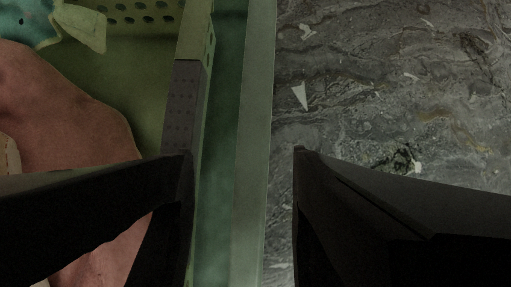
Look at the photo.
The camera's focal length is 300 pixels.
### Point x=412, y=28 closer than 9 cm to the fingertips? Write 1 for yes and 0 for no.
0

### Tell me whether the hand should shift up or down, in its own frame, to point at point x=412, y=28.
up

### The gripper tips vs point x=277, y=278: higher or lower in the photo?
higher

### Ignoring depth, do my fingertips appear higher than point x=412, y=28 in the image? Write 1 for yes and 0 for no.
0

